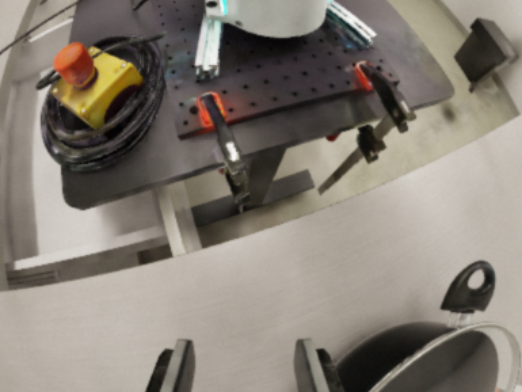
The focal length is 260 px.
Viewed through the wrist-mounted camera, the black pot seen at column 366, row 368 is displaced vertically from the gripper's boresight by 4.3 inches down.
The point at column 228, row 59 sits 11.7 inches from the gripper's fingertips.
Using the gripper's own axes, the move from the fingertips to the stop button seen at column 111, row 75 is 5.3 inches to the left, 6.6 inches up and 5.7 inches forward.
